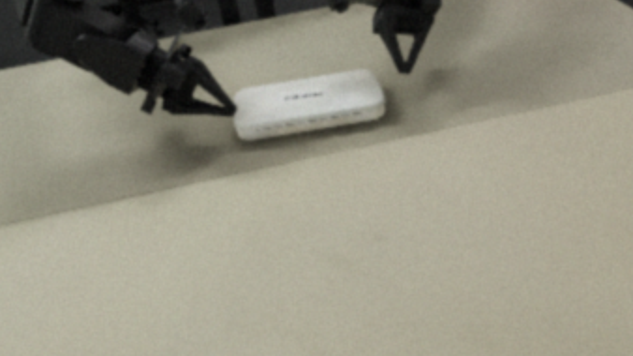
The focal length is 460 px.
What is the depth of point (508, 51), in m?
0.694
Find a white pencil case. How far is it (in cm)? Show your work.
Position in the image: (334, 100)
Opposite edges: (234, 116), (383, 91)
Span in pixels = sqrt((383 - 234)**2 + (116 - 91)**2) = 151 px
Physical span ~ 20.1 cm
Depth = focal length * physical span / span in pixels = 460 * 20.1 / 151 = 61.2 cm
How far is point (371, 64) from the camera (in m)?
0.709
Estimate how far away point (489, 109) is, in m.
0.597
